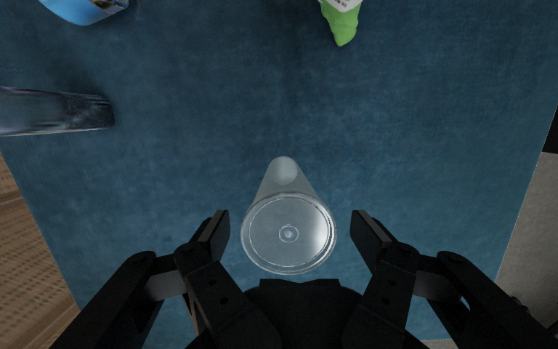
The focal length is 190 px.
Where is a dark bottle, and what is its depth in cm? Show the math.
Position in the image: (69, 107)
Edges: (57, 91), (57, 133)
Size in pixels = 133 - 91 = 42 px
Physical size ~ 3.8 cm
Depth = focal length * physical size / size in pixels = 190 * 3.8 / 42 = 17.2 cm
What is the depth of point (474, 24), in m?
0.207
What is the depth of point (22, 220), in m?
0.705
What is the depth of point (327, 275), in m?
0.308
